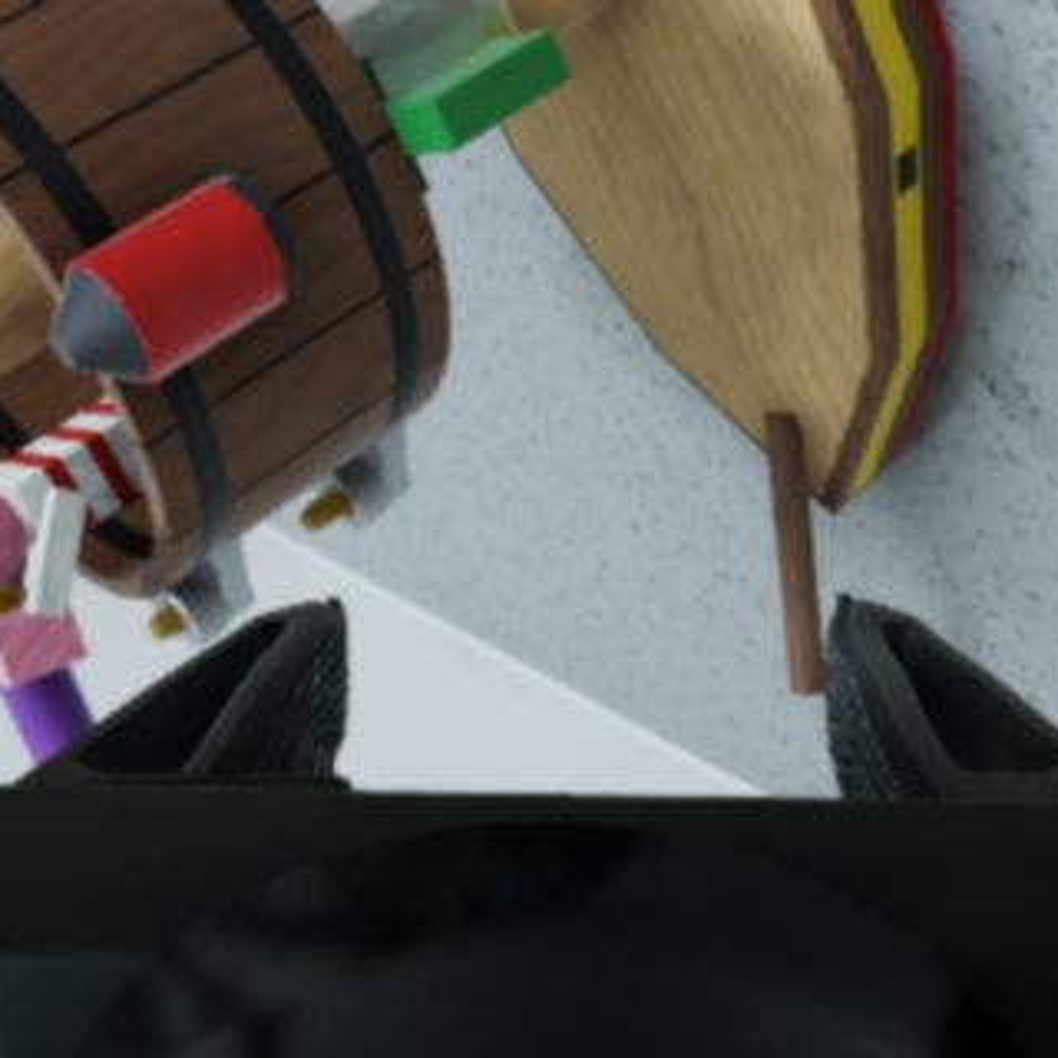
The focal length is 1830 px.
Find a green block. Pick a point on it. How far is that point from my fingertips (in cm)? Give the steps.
Where the fingertips would meet: pixel (588, 652), depth ≈ 19.1 cm
Green block: pixel (484, 81), depth ≈ 26.1 cm
Ahead = object depth - fingertip depth = 26.1 - 19.1 = 7.0 cm
Right of the fingertips ≈ -1.6 cm
Down from the fingertips ≈ -7.7 cm
Distance = √(ahead² + right² + down²) = √(7.0² + (-1.6)² + (-7.7)²) = 10.5 cm
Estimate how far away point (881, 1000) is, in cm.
9.1
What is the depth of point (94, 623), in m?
0.711
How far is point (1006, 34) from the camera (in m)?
0.320
